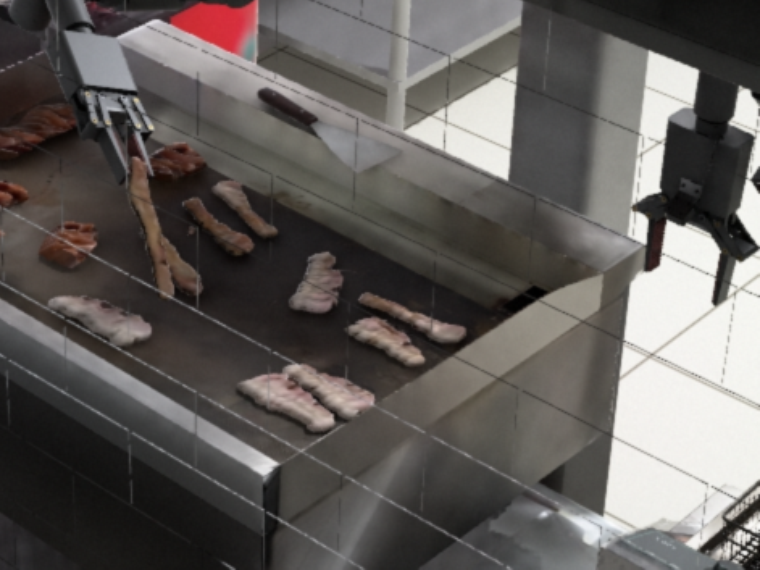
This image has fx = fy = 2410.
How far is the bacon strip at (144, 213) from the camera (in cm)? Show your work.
Real size ≈ 18.2 cm
Edge pixels: (132, 158), (164, 300)
Apparent size = √((164 − 132)² + (300 − 158)²) = 146 px
Distance from the camera = focal length × real size ÷ apparent size = 2410 × 18.2 ÷ 146 = 300.4 cm
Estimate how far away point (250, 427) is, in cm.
281.9
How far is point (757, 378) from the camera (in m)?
4.61
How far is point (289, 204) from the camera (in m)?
3.26
